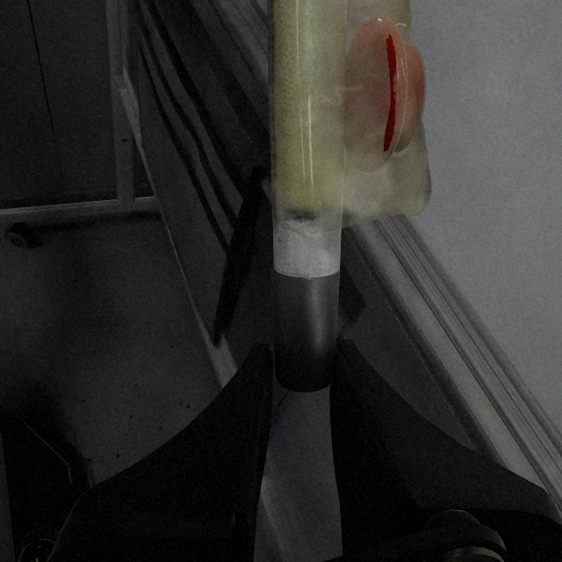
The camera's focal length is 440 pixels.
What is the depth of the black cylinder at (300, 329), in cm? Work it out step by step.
Actual span ≈ 1.5 cm
Edge pixels: (273, 328), (336, 331)
Apparent span = sqrt((336 - 273)^2 + (331 - 328)^2) = 63 px
Depth = focal length * actual span / apparent span = 440 * 1.5 / 63 = 10.5 cm
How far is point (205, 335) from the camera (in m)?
0.565
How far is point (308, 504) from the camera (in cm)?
40.6
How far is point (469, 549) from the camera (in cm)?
4.2
